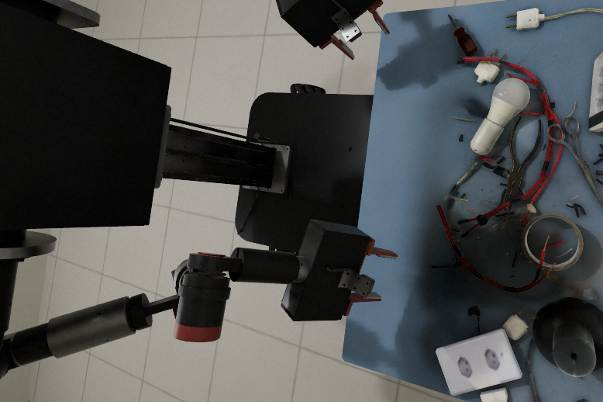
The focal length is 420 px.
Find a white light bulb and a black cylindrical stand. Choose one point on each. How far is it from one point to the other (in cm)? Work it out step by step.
White light bulb: at (504, 103), depth ≈ 67.0 cm
Black cylindrical stand: at (582, 345), depth ≈ 55.0 cm
Difference across the image ≈ 34.8 cm
Depth difference = 67.0 − 55.0 = 12.0 cm
Distance = √(difference across the image² + depth difference²) = √(34.8² + 12.0²) = 36.8 cm
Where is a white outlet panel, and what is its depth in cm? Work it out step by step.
Position in the image: (470, 365)
Edge pixels: (443, 374), (513, 352)
Size in the image = √((513 − 443)² + (374 − 352)²) = 73 px
Real size ≈ 12.4 cm
Depth = focal length × real size ÷ size in the image = 420 × 12.4 ÷ 73 = 71.3 cm
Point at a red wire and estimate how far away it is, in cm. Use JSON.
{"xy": [500, 286], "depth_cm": 67.3}
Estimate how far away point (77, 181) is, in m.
0.635
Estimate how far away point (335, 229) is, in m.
0.598
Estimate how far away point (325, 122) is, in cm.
141.5
